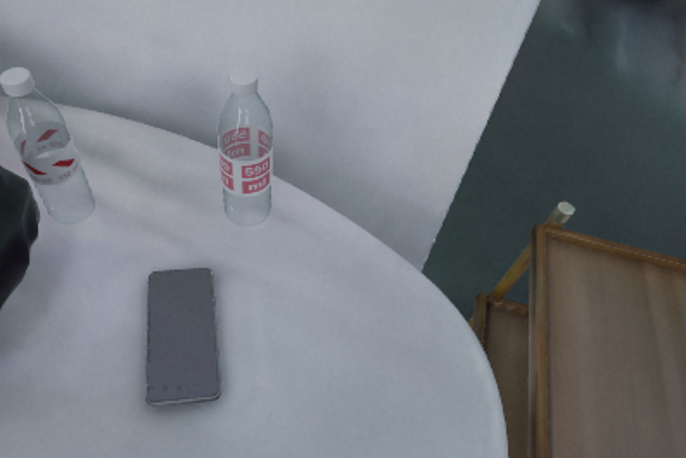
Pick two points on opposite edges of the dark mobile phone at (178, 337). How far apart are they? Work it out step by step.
Actual size ~ 7.5 cm
Edges: (147, 337), (217, 337)
Apparent size = 217 - 147 = 70 px
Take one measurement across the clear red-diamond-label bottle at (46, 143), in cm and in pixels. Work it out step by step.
Actual size ~ 5.9 cm
Edges: (20, 157), (70, 132)
Apparent size = sqrt((70 - 20)**2 + (157 - 132)**2) = 56 px
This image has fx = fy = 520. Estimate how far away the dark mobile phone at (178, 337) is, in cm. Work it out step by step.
Distance from the camera = focal length * actual size / apparent size = 520 * 7.5 / 70 = 55.7 cm
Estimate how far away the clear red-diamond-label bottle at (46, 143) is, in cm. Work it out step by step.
Distance from the camera = focal length * actual size / apparent size = 520 * 5.9 / 56 = 54.8 cm
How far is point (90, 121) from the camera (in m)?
0.792
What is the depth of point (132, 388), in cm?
53.9
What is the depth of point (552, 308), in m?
0.705
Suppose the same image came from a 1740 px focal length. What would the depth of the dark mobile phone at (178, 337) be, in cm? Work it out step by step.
Distance from the camera = focal length * actual size / apparent size = 1740 * 7.5 / 70 = 186.4 cm
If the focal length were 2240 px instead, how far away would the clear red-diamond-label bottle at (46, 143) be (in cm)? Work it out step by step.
Distance from the camera = focal length * actual size / apparent size = 2240 * 5.9 / 56 = 236.0 cm
